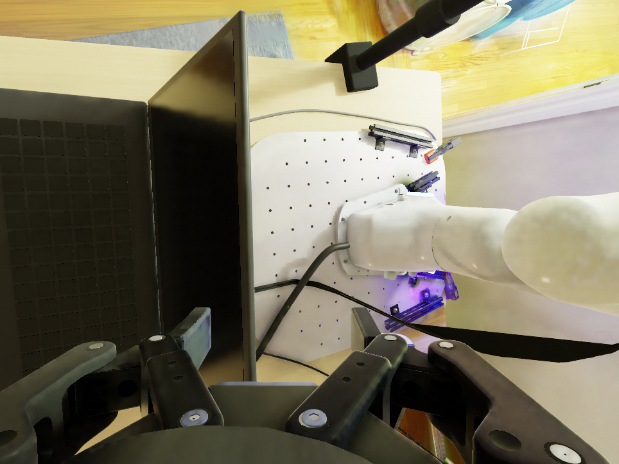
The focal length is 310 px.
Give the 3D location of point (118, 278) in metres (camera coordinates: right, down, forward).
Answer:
(-0.222, 0.053, 0.361)

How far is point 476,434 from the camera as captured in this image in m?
0.071

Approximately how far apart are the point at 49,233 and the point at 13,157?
8.2cm

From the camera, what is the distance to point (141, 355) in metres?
0.105

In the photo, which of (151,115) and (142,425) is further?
(151,115)

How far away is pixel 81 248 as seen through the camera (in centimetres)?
34.2

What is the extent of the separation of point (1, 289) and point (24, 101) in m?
0.193

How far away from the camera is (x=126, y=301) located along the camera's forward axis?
368 mm

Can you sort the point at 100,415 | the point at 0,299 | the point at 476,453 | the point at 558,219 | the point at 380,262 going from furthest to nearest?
the point at 380,262 > the point at 0,299 > the point at 558,219 > the point at 100,415 > the point at 476,453

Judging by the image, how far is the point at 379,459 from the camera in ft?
0.215

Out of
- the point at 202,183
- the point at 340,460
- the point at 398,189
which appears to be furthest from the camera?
the point at 398,189

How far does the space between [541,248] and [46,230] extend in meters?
0.498

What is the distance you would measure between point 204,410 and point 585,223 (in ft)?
1.137

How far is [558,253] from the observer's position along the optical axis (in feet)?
0.955

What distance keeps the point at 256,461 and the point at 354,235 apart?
55.0 centimetres

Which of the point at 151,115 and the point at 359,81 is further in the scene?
the point at 359,81

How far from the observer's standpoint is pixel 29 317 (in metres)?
0.330

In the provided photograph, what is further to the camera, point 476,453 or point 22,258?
point 22,258

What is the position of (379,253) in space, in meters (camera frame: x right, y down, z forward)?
(0.122, 0.036, 0.552)

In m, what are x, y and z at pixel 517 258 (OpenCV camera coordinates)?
(0.210, 0.026, 0.324)

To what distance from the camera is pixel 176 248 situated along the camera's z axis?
1.003 ft

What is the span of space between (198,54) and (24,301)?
315 millimetres

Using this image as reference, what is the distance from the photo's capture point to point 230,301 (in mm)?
219
